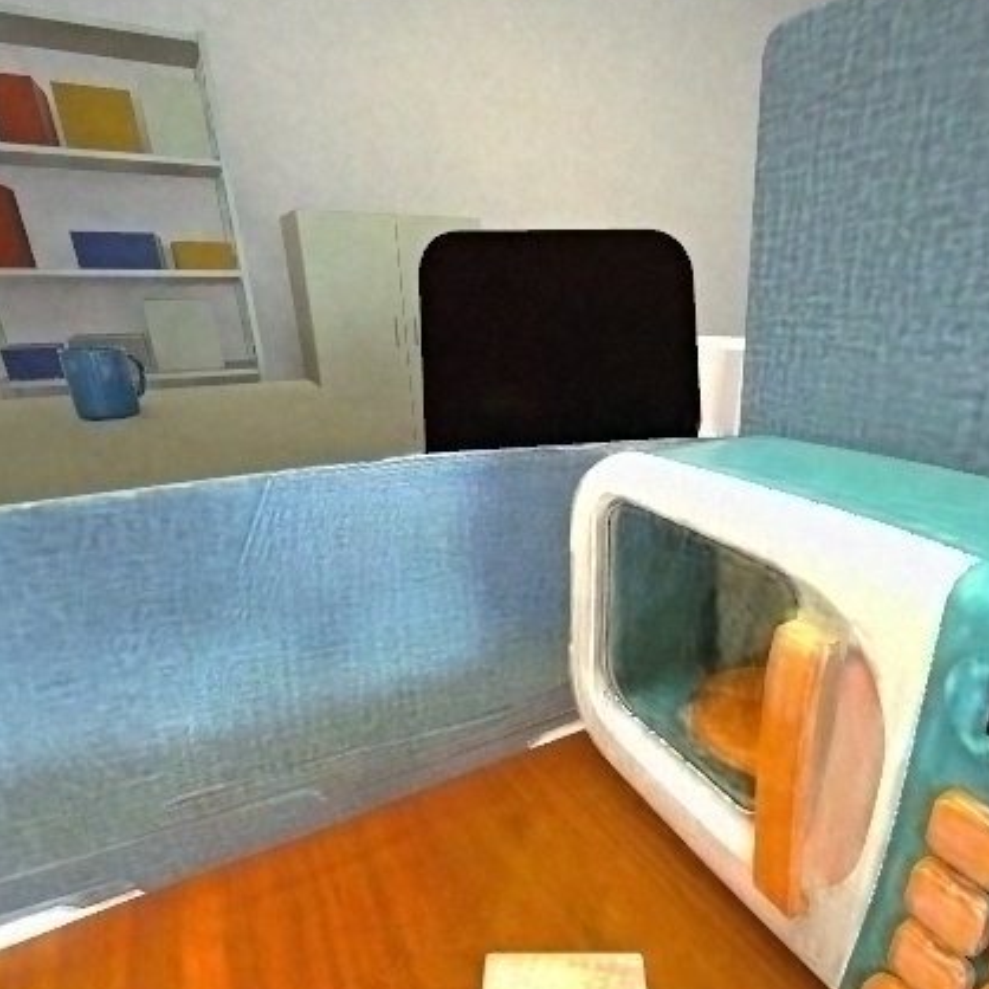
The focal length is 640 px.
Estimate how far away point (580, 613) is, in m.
0.288
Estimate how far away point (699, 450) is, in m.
0.249
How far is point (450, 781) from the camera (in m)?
0.296
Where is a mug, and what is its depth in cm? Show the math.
Pixel: (86, 375)
Edges: (68, 385), (146, 380)
Size in the image = √((146 − 68)² + (385 − 380)²) = 78 px
Physical size ≈ 11.0 cm
Distance from the camera = focal length × physical size ÷ size in the image = 640 × 11.0 ÷ 78 = 90.3 cm
